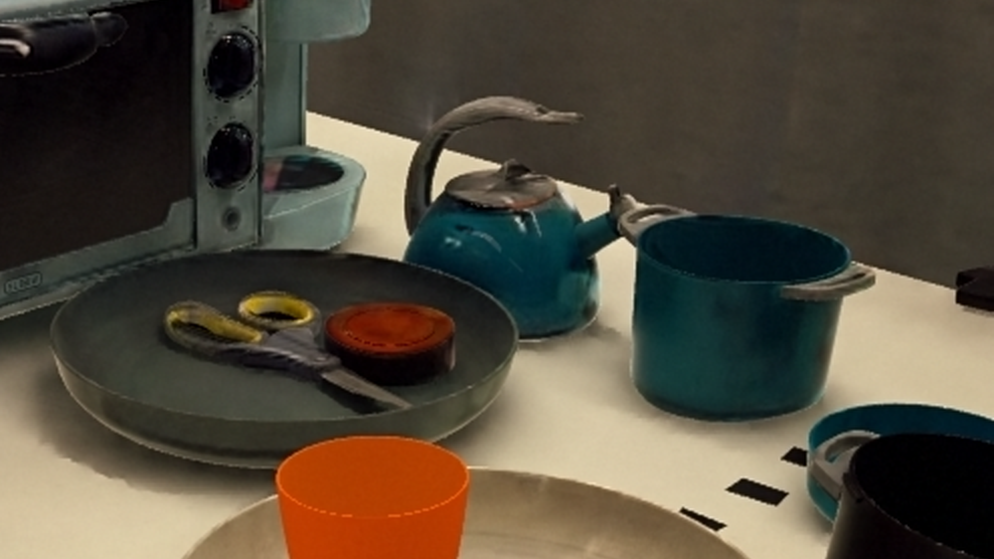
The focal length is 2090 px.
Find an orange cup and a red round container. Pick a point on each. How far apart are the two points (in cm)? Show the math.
Orange cup: at (399, 557), depth ~ 81.6 cm
Red round container: at (387, 328), depth ~ 115.2 cm
Offset across the image ~ 9.7 cm
Depth offset = 115.2 - 81.6 = 33.6 cm
Distance = sqrt(offset across the image**2 + depth offset**2) = sqrt(9.7**2 + 33.6**2) = 35.0 cm
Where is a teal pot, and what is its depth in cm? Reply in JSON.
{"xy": [703, 322], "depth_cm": 108.7}
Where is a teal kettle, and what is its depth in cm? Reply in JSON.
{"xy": [455, 242], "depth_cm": 120.6}
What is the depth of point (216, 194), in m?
1.237
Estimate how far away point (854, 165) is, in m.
1.642
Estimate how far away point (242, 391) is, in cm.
111.7
